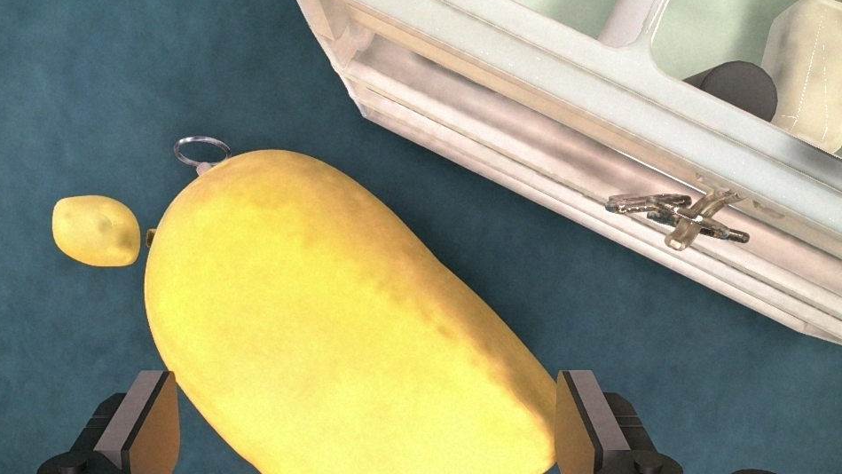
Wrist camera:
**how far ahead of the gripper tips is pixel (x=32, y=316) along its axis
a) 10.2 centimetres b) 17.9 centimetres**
b

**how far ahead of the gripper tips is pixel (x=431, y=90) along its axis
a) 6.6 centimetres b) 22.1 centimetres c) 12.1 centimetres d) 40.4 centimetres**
a

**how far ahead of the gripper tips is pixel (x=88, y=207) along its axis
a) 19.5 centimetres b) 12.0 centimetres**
b

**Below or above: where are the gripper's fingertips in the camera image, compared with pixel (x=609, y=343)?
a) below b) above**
a

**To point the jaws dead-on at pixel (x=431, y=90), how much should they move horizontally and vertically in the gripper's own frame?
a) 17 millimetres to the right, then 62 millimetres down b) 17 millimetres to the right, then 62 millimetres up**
b

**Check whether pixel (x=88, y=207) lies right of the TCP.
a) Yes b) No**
b

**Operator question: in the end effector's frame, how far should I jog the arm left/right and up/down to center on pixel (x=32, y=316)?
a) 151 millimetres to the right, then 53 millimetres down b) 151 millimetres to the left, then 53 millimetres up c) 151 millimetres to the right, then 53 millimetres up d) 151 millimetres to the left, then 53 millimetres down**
d

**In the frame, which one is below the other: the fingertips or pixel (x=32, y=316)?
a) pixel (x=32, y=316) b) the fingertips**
b

